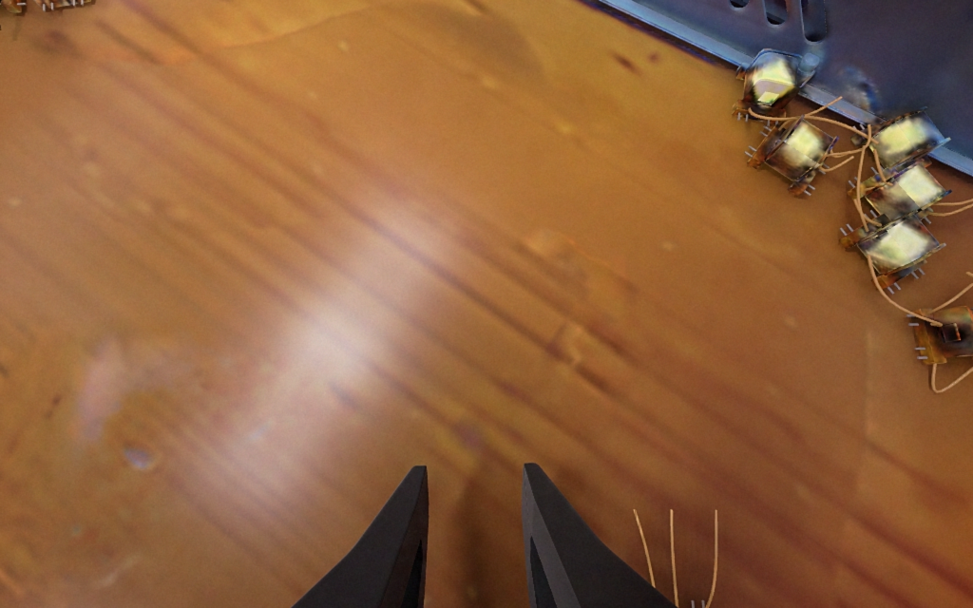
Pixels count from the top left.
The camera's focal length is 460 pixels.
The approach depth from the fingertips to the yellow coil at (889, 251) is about 51 millimeters.
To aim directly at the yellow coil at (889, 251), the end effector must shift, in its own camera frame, up.
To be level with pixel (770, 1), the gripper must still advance 120 millimeters.
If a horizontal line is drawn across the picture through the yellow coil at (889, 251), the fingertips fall below it.
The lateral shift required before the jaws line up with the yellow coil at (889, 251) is 127 millimeters right.
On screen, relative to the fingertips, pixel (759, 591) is lower.
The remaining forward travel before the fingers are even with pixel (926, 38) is 72 millimeters.
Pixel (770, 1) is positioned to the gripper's right.
